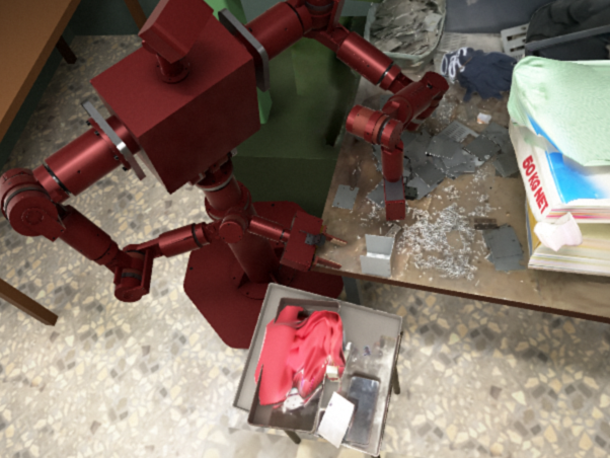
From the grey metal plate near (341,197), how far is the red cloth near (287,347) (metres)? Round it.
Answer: 0.4
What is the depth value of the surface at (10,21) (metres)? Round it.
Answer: 2.2
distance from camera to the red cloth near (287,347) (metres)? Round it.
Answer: 1.4
